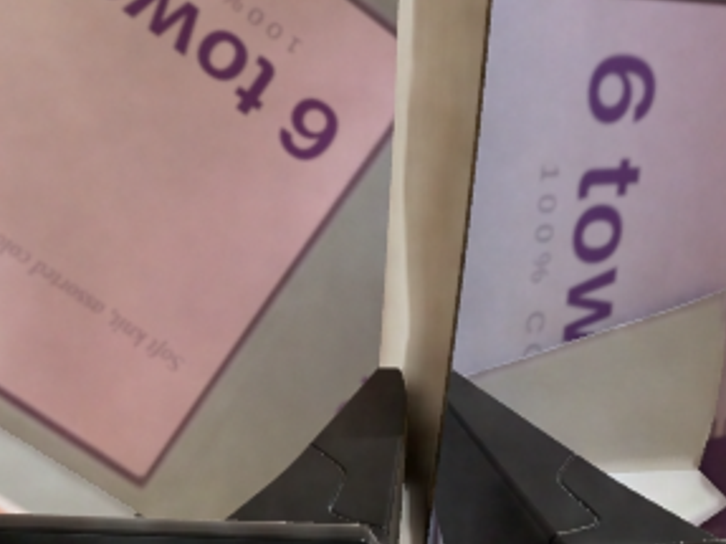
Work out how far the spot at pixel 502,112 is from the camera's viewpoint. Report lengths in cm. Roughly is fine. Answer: 15
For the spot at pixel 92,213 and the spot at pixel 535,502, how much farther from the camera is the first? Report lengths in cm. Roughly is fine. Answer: 16
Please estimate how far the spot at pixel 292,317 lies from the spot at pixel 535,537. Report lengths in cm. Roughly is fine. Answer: 18
